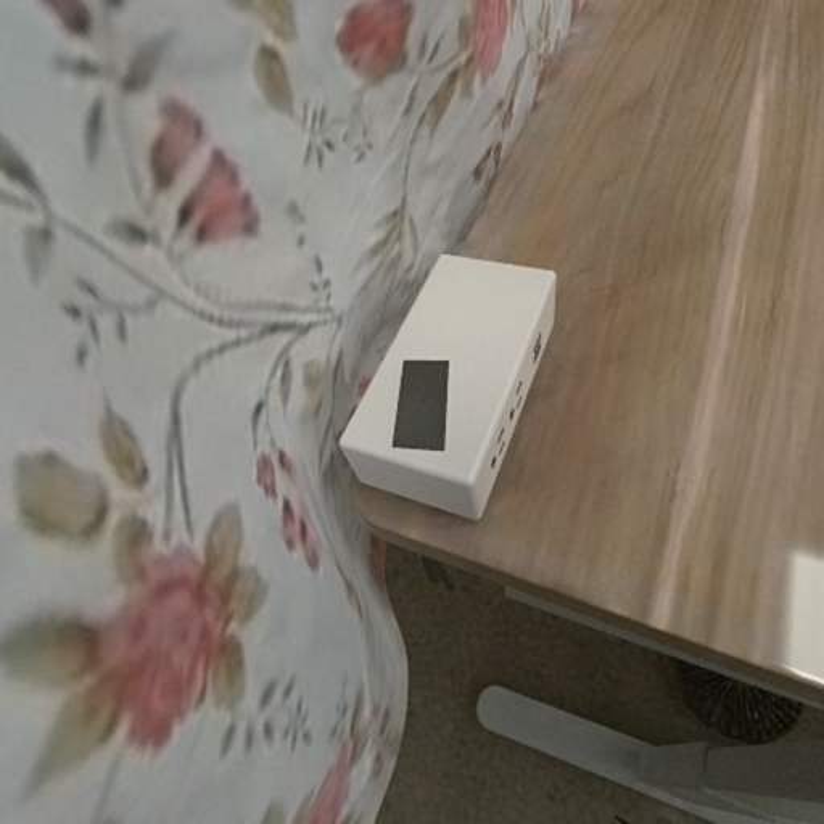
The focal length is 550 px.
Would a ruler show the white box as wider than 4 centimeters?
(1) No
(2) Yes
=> 2
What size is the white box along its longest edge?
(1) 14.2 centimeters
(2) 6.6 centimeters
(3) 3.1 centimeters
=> 1
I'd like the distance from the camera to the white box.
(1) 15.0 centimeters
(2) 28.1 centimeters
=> 2
